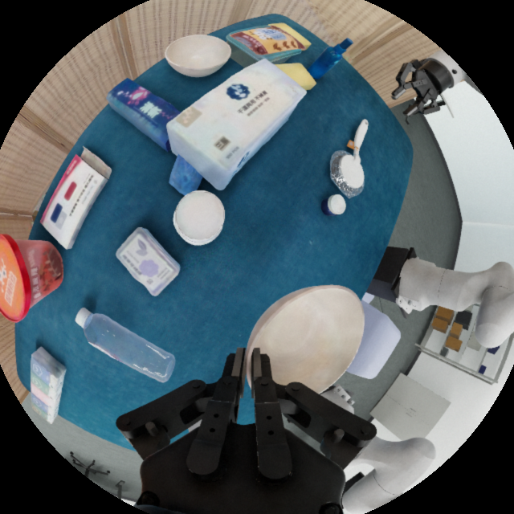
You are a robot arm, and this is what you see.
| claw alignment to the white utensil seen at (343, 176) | 171mm right, then 210mm up |
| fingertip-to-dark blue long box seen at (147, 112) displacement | 154mm left, then 284mm up, then 93mm forward |
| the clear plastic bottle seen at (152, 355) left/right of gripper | left |
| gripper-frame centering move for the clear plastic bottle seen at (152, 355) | 155mm left, then 83mm down |
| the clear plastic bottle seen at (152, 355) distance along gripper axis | 95mm |
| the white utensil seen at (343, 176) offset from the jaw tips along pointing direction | 211mm |
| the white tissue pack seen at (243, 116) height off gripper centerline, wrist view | 247mm up |
